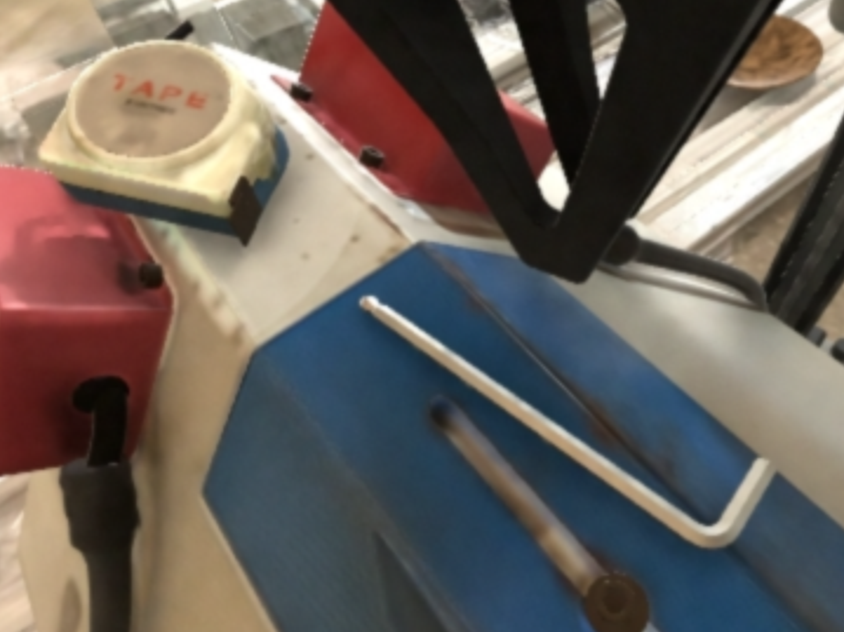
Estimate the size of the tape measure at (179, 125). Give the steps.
True span ~ 6.2 cm
Endpoints: (134, 215), (215, 54)
Span in pixels = sqrt((215 - 134)**2 + (215 - 54)**2) = 180 px
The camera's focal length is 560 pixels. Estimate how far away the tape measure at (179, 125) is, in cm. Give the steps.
Distance from the camera = focal length * true span / span in pixels = 560 * 6.2 / 180 = 19.3 cm
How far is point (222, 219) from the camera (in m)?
0.185
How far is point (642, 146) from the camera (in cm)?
7.1
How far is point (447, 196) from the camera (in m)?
0.241
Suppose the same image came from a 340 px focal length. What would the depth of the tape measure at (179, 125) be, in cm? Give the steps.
Distance from the camera = focal length * true span / span in pixels = 340 * 6.2 / 180 = 11.7 cm
